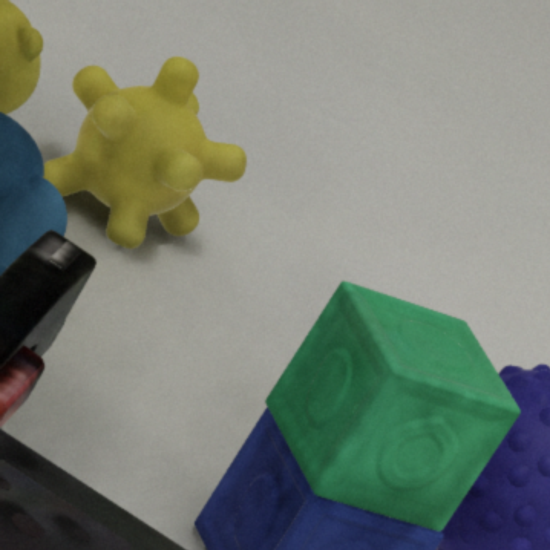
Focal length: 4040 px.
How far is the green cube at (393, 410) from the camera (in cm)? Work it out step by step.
Actual span ≈ 7.5 cm
Opposite edges: (298, 349), (483, 468)
Apparent span = √((483 - 298)² + (468 - 349)²) = 220 px
Depth = focal length · actual span / apparent span = 4040 · 7.5 / 220 = 137.7 cm
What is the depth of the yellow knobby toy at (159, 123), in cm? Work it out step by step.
Actual span ≈ 5.9 cm
Opposite edges: (94, 196), (197, 82)
Apparent span = √((197 - 94)² + (196 - 82)²) = 154 px
Depth = focal length · actual span / apparent span = 4040 · 5.9 / 154 = 154.8 cm
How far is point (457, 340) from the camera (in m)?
1.371
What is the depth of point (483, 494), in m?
1.437
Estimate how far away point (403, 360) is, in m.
1.331
